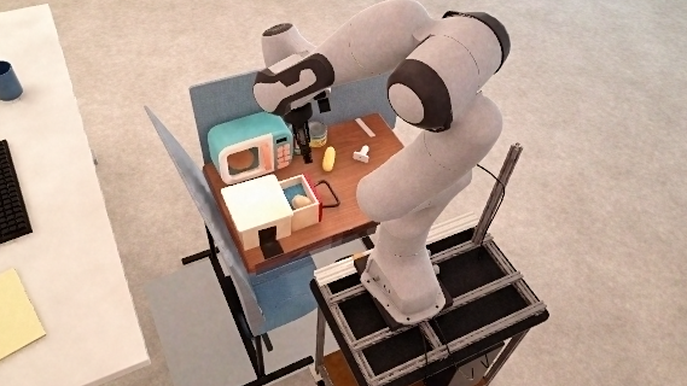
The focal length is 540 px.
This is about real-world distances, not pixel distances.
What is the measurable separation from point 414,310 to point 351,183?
1.498 ft

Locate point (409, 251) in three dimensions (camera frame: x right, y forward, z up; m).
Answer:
(0.148, 1.204, -0.131)

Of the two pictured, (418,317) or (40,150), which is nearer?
(418,317)

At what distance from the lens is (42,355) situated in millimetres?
1138

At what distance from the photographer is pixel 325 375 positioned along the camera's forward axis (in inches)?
68.00

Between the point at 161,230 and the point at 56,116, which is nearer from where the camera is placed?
the point at 56,116

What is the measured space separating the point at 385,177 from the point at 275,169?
2.052ft

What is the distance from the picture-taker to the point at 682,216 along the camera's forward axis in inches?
95.98

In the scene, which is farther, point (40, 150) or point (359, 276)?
point (40, 150)

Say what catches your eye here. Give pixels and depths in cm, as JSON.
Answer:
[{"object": "red fronted drawer", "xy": [314, 211], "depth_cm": 143.3}, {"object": "teal toy microwave", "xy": [255, 144], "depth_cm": 146.3}, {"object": "white drawer cabinet", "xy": [261, 208], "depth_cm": 137.4}]

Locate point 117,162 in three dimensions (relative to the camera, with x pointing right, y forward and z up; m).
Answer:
(-1.033, 2.450, 0.141)

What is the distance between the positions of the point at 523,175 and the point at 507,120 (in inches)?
14.96

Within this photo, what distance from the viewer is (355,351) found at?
125.0 centimetres

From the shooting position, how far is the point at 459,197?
95.84 inches

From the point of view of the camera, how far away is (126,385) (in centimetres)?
181.3

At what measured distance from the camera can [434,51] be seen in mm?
771

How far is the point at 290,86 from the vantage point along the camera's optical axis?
1.003m

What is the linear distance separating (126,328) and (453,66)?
0.903 metres
